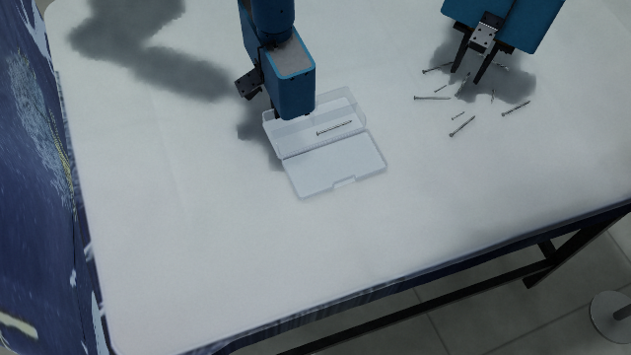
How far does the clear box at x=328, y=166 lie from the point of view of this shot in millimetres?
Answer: It's 783 millimetres away.
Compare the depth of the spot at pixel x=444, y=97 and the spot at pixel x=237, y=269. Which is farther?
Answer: My answer is the spot at pixel x=444, y=97.
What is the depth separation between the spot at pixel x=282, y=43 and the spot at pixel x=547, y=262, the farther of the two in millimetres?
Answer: 704 millimetres, approximately.
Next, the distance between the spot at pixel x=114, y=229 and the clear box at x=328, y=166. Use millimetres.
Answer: My estimate is 292 millimetres.
